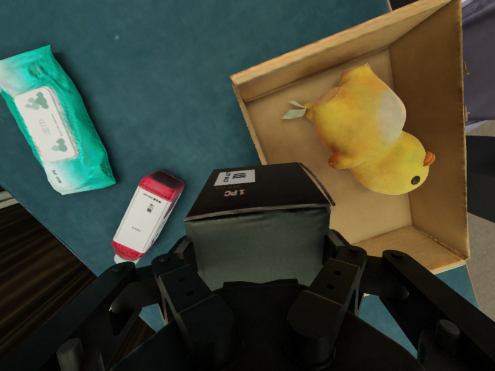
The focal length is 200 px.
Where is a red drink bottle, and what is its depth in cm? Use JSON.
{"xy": [150, 203], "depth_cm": 31.0}
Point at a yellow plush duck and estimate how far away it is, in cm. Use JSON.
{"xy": [400, 159], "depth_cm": 26.6}
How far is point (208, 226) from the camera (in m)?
0.12
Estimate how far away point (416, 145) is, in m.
0.27
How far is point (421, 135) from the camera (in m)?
0.31
